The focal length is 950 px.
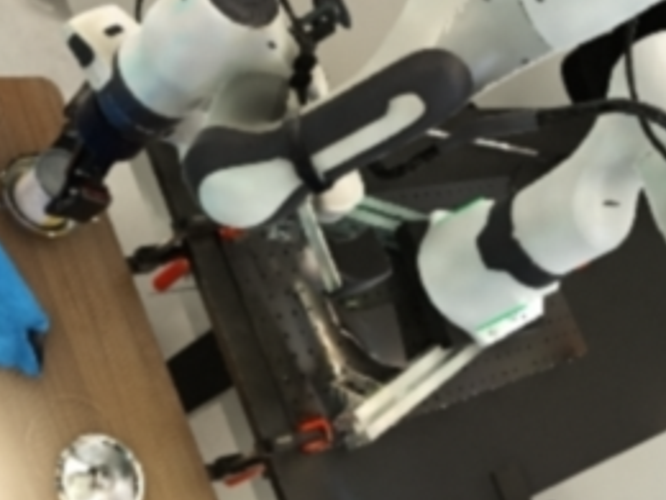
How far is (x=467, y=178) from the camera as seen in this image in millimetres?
1481

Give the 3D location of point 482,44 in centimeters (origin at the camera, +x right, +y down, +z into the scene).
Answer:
(10.4, -14.3, 70.6)

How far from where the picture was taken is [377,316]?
3.816ft

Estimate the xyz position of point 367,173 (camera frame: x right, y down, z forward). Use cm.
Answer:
(4.5, -10.2, 133.6)

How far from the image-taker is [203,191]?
788 mm

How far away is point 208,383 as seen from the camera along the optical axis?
1192mm

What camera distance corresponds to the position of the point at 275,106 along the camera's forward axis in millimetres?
806

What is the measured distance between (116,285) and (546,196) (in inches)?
19.38

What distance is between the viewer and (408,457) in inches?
45.43

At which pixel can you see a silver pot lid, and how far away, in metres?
(90, 483), 0.943 metres

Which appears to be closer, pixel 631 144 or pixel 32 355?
pixel 32 355

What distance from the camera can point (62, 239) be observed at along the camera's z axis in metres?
1.05

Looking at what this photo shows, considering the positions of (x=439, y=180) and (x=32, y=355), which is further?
(x=439, y=180)

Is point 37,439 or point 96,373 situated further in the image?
point 96,373

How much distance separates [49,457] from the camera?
0.93 m

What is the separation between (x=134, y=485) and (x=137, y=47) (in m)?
0.45

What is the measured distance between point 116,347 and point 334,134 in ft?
1.41

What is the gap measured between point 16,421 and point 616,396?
94.1cm
